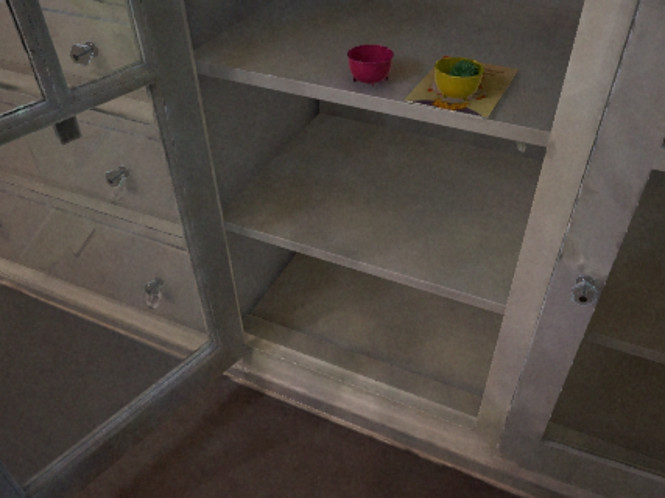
**Question:** How far into the scene is the colorful card at (489, 91), counting from the camera? (in cm) Number only.
**Answer:** 71.6

**Question:** Can you tell me whether point (341, 262) or the pink container at (365, 58) is closer to the camera?
**Answer:** pink container at (365, 58)

**Question:** The colorful card at (489, 91) from the pink container at (365, 58), distance? (in cm) Number only.
**Answer:** 16.8

**Question:** How far into the scene is point (561, 148), counting from the camera? (in cm) Number only.
**Answer:** 62.2

**Question:** Point (265, 98) and the yellow container at (455, 89): which is further from the camera?
**Answer:** point (265, 98)

